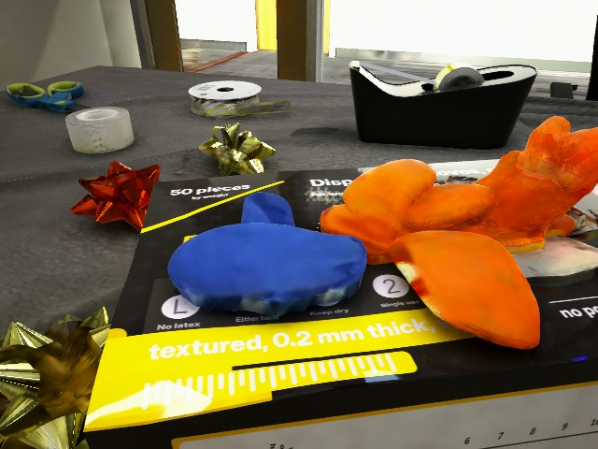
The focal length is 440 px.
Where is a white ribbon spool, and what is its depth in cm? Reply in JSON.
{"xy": [216, 102], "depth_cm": 46.7}
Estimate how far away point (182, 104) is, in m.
0.524
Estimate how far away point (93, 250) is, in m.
0.258
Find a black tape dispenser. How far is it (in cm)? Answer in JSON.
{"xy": [444, 124], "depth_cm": 38.4}
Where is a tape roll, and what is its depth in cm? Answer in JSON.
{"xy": [463, 74], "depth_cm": 37.6}
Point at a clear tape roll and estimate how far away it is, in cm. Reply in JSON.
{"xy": [108, 137], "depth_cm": 38.4}
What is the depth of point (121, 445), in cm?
10.1
